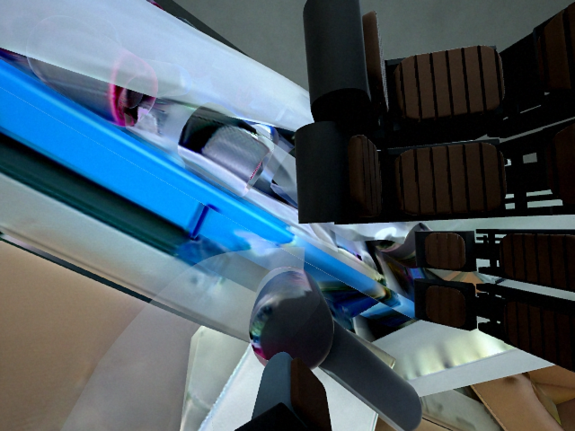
Operator: Out of the surface at (509, 422) and the surface at (113, 136), which is closer in? Reply in plain English.
Robot: The surface at (113, 136) is nearer the lens.
Operator: Would you say the handheld appliance located at (318, 338) or the surface at (517, 298) is farther from the camera? Reply in plain English.
Robot: The handheld appliance located at (318, 338) lies farther out.
Operator: depth of the surface at (214, 239)
Reply in plain English.
Robot: Looks like 22.5 cm.
Operator: Estimate depth: the surface at (135, 310). Reply in plain English.
Robot: It's 14.9 cm away.
Operator: Based on this photo, what's the distance between the surface at (60, 303) and the handheld appliance located at (318, 338)? Reply in plain English.
Robot: About 15.9 cm apart.
